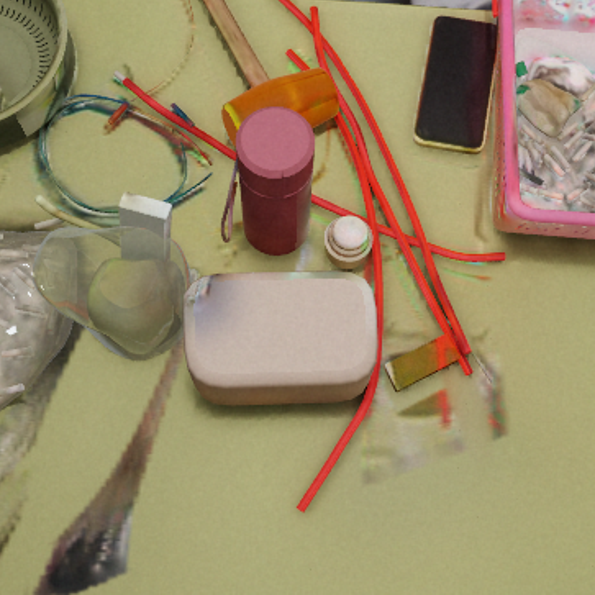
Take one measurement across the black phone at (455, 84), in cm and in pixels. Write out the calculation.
Physical span ~ 7.9 cm
Endpoints: (422, 79), (491, 90)
Span in the image = sqrt((491 - 422)**2 + (90 - 79)**2) = 70 px
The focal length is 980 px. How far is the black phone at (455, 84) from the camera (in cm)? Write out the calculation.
Distance = focal length * physical span / span in the image = 980 * 7.9 / 70 = 110.6 cm
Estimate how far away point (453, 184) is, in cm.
108.7
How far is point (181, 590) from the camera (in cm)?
93.6
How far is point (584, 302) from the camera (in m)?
1.048
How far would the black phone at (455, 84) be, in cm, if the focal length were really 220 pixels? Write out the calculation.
Distance = focal length * physical span / span in the image = 220 * 7.9 / 70 = 24.8 cm
